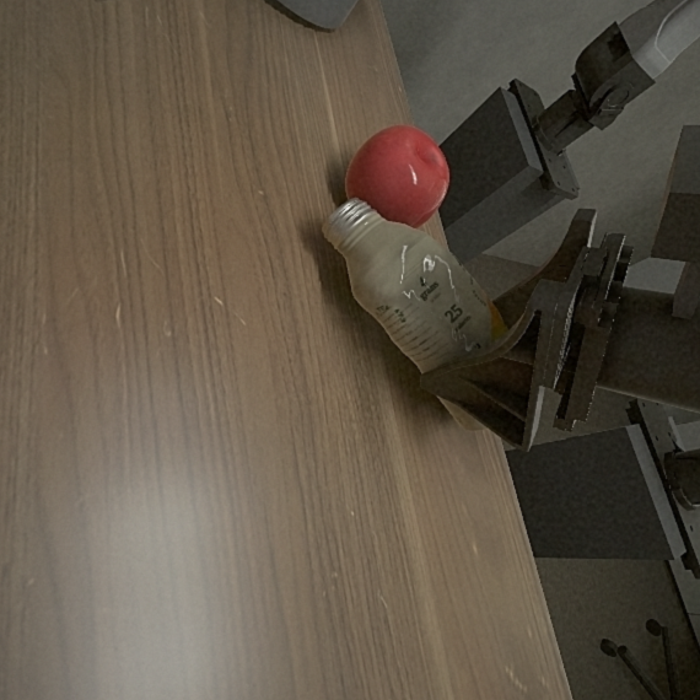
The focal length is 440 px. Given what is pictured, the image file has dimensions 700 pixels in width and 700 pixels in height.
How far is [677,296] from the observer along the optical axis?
7.93 inches

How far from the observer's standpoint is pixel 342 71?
412mm

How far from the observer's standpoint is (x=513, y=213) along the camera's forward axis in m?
0.70

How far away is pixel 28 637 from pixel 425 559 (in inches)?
7.92

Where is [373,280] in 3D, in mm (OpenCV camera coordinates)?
(15, -43, 270)

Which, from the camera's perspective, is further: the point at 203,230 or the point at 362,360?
the point at 362,360

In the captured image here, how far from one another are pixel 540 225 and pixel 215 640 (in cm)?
207.4

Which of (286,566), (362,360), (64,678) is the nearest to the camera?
(64,678)

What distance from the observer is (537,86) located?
118.9cm

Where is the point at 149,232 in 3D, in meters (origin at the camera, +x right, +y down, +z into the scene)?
(-0.113, -0.066, 0.252)

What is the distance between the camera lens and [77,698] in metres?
0.17

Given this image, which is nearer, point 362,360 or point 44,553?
point 44,553

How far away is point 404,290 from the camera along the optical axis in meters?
0.27

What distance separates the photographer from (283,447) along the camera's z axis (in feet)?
0.83

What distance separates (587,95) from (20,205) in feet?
2.07

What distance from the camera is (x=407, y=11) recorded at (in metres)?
0.94

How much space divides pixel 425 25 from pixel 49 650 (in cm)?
119.4

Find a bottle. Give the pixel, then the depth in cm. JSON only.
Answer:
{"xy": [426, 311], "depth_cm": 27.0}
